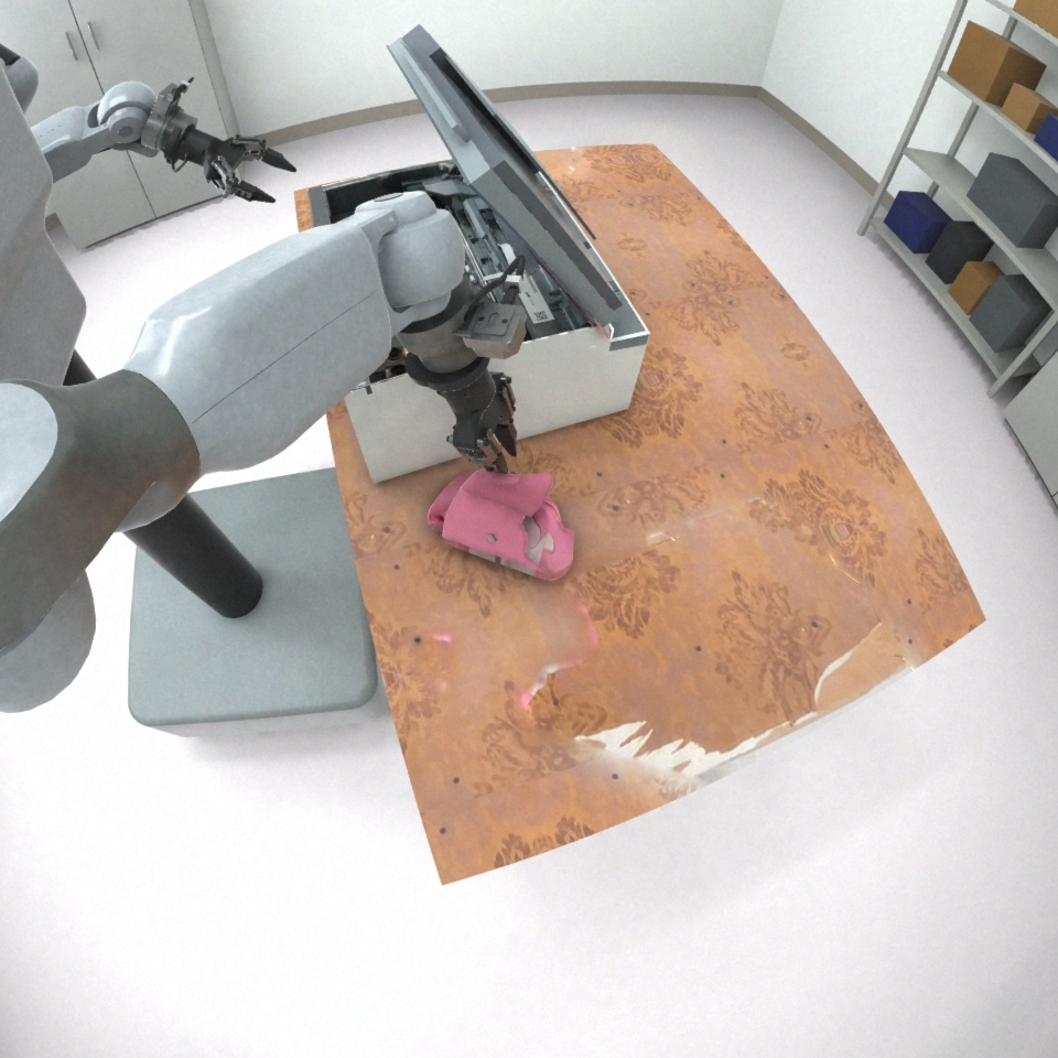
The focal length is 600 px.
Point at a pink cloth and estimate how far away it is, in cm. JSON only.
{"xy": [519, 537], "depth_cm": 69.9}
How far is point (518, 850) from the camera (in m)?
0.591
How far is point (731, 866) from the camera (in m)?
1.196
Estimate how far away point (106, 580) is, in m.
1.506
